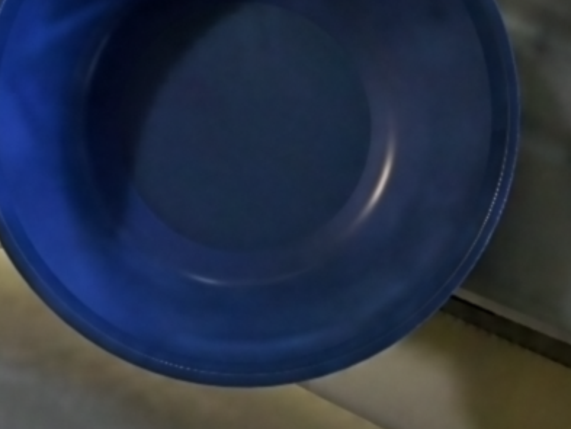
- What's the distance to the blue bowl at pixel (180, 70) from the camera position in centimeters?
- Approx. 18.6cm
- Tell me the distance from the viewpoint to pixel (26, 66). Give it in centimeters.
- Approx. 16.1cm
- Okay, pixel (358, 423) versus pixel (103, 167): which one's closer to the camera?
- Pixel (103, 167)
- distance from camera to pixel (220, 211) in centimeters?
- Approx. 18.7cm
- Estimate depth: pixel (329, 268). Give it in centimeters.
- Approx. 18.4cm
